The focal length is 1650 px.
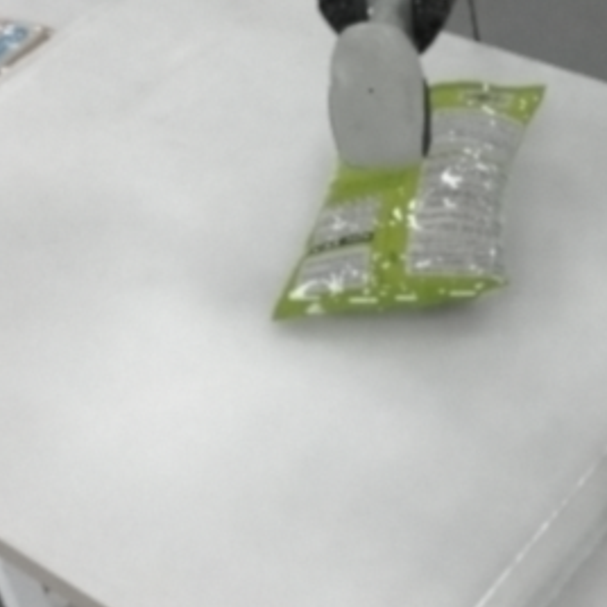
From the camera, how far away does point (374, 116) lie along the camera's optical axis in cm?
109.6

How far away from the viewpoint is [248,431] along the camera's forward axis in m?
1.117

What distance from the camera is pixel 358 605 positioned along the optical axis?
996 mm

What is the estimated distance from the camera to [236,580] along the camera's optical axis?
3.368 feet

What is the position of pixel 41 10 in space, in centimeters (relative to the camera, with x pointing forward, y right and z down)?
(165.4, -26.0, -29.3)

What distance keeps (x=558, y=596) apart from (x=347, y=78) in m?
0.363

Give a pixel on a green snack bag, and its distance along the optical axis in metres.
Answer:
(406, 229), 1.155 metres

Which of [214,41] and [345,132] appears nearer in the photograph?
[345,132]

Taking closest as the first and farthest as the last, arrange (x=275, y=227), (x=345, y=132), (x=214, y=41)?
(x=345, y=132) → (x=275, y=227) → (x=214, y=41)

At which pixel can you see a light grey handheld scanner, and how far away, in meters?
(379,55), 1.078 meters

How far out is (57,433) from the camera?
114.8 centimetres

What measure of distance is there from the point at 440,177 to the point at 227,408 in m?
0.222

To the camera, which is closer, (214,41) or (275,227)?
(275,227)

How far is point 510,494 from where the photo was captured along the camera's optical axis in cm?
103.7

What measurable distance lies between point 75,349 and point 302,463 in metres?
0.214

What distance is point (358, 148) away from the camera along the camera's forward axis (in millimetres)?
1113

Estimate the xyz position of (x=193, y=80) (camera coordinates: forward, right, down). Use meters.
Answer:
(1.439, -0.096, -0.194)

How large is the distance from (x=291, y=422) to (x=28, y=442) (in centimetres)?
18.1

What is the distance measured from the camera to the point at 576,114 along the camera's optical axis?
1311 mm
